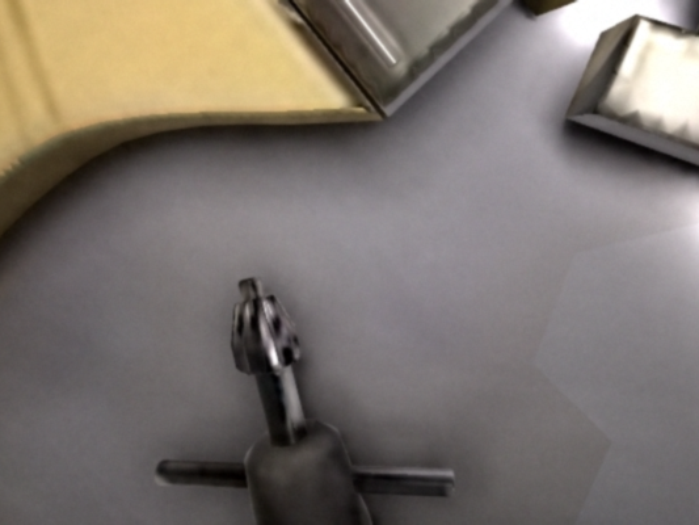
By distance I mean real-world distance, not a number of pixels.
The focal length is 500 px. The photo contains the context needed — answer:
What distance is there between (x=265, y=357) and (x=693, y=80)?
2.71 inches

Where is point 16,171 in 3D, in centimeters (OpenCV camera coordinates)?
(-4.9, -1.3, 7.1)

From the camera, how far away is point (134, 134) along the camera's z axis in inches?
3.08

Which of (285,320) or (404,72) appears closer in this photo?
(404,72)

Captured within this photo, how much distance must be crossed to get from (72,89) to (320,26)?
34mm

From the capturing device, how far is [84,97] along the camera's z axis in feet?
0.212

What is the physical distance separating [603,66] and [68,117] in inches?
2.82

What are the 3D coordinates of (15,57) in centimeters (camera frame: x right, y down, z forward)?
(-4.4, -2.7, 6.4)

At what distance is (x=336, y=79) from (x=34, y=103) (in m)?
0.041

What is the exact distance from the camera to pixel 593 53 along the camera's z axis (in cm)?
7.4

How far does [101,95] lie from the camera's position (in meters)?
0.064

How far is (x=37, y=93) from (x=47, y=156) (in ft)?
0.034

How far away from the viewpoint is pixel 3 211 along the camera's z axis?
0.269ft

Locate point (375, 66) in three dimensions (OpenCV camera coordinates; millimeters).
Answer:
(3, -23, 59)

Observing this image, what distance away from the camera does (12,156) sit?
69 mm

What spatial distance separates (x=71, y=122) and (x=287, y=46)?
3.1 cm

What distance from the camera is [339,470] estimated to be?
0.081 meters

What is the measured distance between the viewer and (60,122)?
0.216ft

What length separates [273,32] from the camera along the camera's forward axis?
0.060 metres
